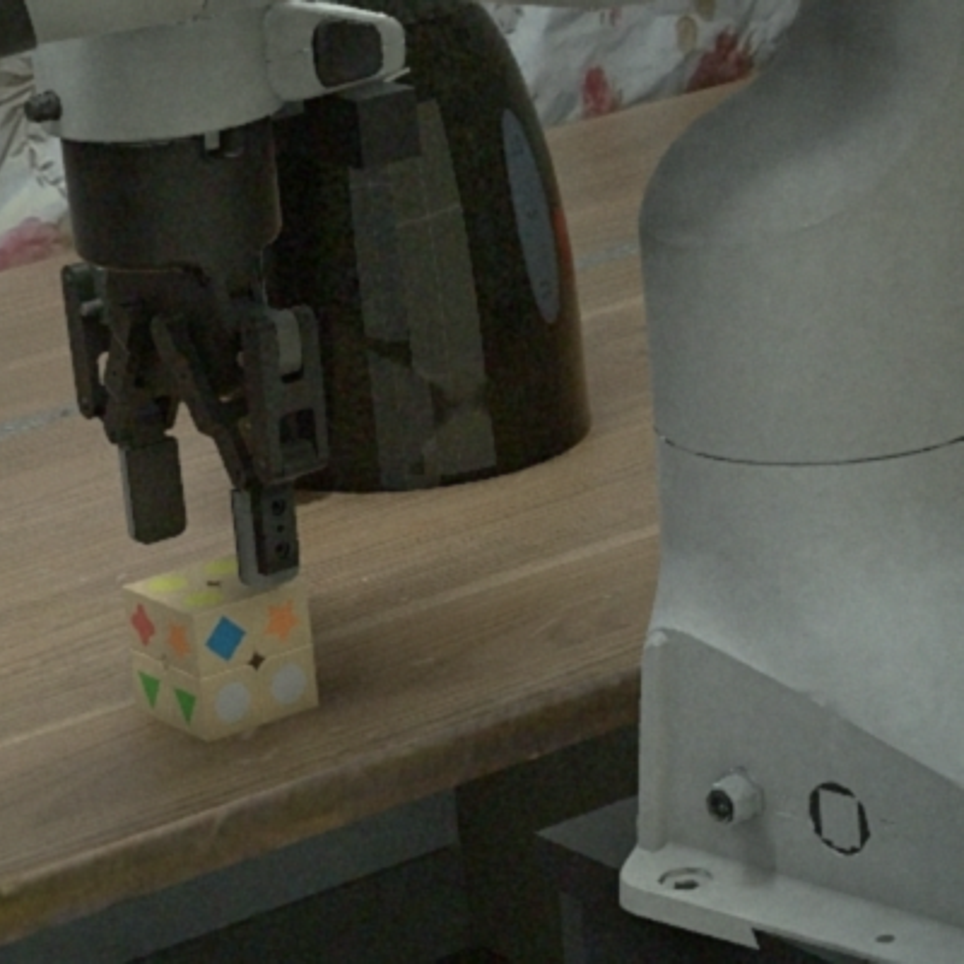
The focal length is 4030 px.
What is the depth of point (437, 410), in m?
1.709
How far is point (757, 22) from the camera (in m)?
2.465
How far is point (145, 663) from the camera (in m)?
1.487
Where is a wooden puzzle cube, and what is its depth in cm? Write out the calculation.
Pixel: (201, 685)
Endpoints: (130, 657), (310, 636)
Size in the image = sqrt((310 - 130)**2 + (657 - 636)**2) = 181 px
Real size ~ 6.9 cm
Depth = focal length * real size / size in the image = 4030 * 6.9 / 181 = 153.6 cm
